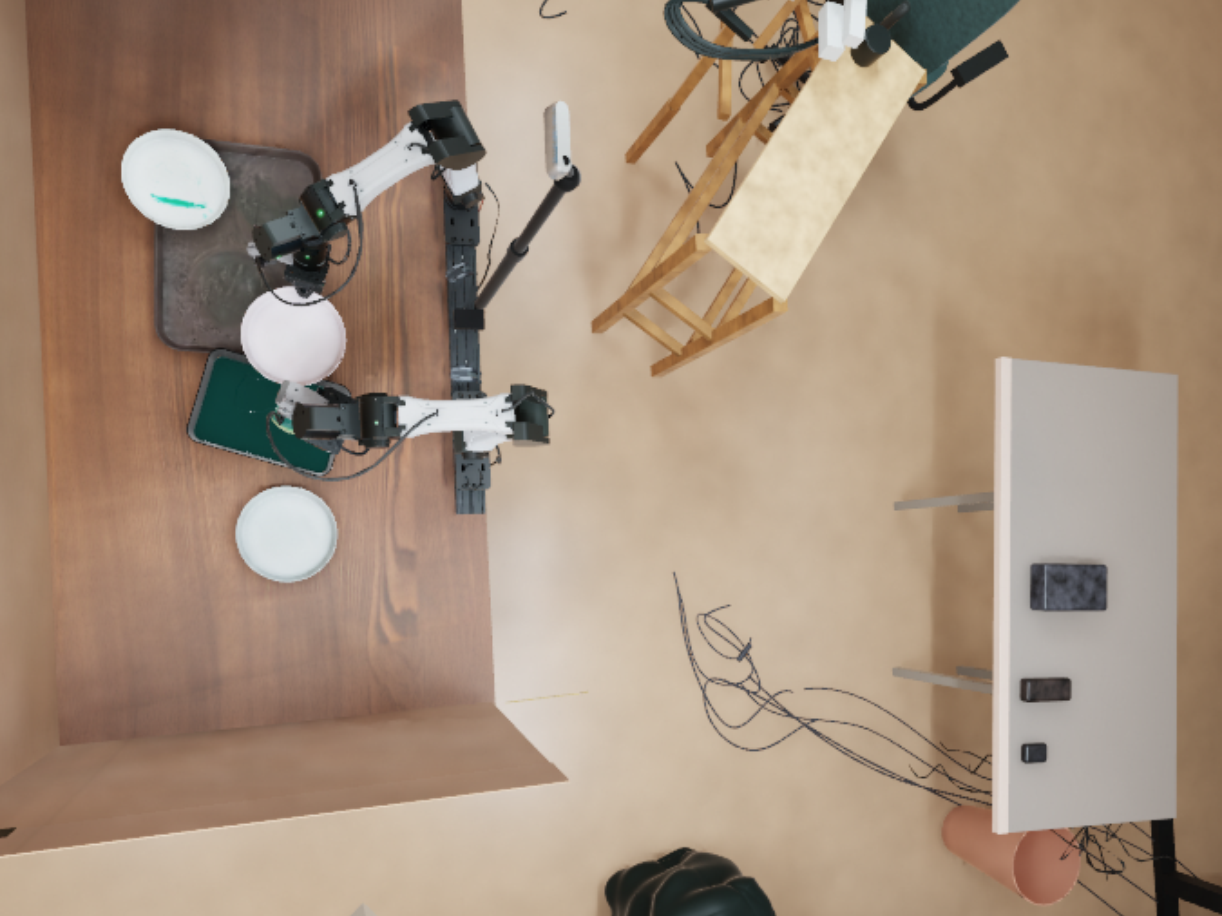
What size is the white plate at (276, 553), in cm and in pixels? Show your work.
Actual size ≈ 18.5 cm
Edge pixels: (235, 534), (336, 534)
Size in the image = 336 - 235 = 101 px
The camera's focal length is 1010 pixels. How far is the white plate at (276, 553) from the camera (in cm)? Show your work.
Depth = focal length * actual size / size in the image = 1010 * 18.5 / 101 = 185.0 cm
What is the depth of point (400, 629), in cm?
205.2
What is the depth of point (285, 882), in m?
2.691
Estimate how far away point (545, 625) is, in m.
2.931
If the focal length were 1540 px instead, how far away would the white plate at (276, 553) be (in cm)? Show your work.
Depth = focal length * actual size / size in the image = 1540 * 18.5 / 101 = 282.1 cm
